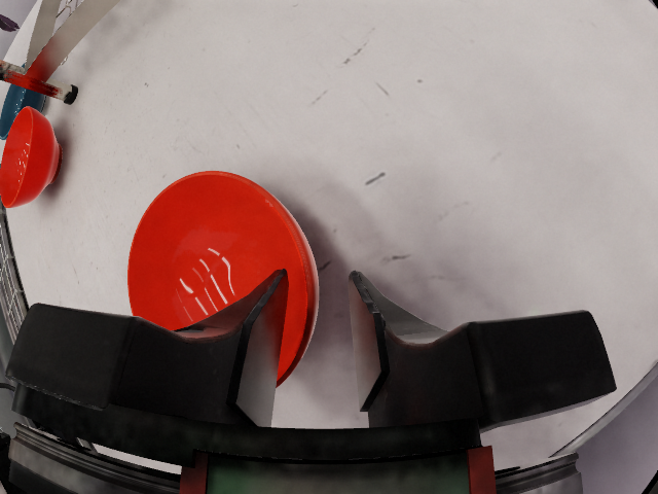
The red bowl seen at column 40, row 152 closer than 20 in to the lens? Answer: Yes.
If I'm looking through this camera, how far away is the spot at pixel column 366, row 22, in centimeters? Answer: 18 cm.
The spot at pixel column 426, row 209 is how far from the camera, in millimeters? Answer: 172 mm.
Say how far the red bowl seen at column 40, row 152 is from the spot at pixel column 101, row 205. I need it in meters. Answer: 0.10 m.
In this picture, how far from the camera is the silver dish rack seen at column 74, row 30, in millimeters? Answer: 191 mm.
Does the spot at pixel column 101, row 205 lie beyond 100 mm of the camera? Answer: Yes.
